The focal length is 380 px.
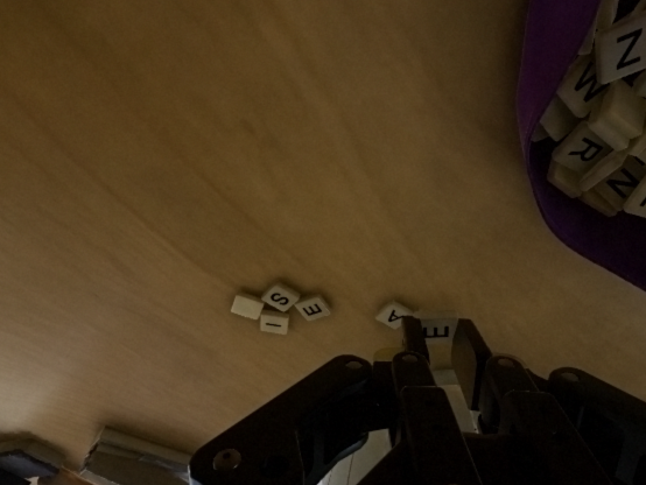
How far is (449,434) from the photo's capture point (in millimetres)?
78

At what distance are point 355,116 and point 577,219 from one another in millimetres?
118

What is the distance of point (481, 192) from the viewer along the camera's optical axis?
0.194 meters

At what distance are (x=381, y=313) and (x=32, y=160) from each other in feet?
0.699

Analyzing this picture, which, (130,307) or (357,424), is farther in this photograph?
(130,307)

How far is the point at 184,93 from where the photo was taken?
7.48 inches

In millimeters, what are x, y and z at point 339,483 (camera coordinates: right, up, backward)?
(14, -153, -233)

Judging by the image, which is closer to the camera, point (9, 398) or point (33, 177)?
point (33, 177)

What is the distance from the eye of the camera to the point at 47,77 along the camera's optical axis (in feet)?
0.645

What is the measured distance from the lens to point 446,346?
272 millimetres

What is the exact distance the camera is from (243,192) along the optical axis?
0.714ft

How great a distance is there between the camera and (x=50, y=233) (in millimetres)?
257

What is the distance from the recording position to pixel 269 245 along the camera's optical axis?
23.7 centimetres

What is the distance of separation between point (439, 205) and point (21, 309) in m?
0.307

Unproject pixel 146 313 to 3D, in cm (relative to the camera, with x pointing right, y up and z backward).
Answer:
(-12.1, -5.3, -29.3)

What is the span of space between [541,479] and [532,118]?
12.4 cm

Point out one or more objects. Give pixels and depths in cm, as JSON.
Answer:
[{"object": "grey stapler", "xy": [161, 478], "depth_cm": 40.8}]

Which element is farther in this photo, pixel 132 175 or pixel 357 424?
pixel 132 175
